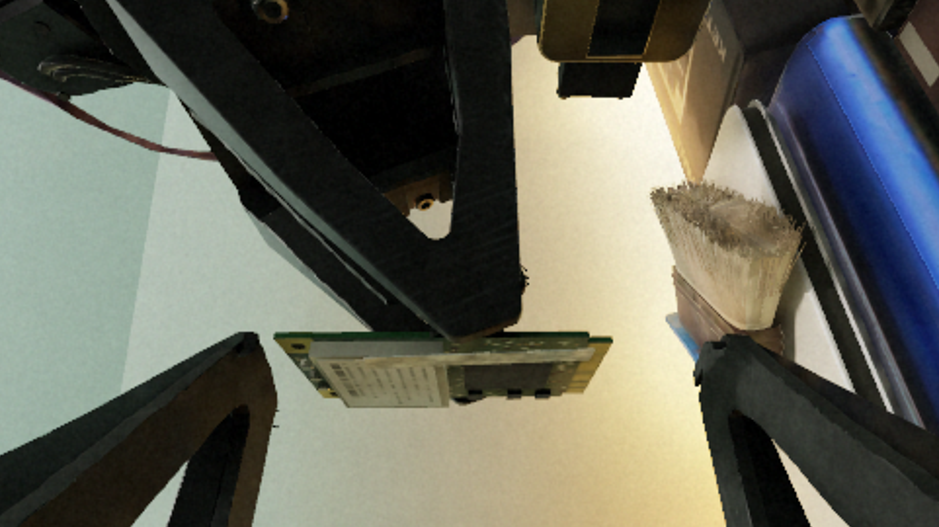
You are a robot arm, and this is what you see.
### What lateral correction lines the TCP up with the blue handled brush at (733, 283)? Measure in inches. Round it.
right by 3

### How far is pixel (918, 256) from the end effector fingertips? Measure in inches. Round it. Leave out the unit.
6

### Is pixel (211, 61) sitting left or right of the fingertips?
left

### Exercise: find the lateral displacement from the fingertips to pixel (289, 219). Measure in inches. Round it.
left by 2

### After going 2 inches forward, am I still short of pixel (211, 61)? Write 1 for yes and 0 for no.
0

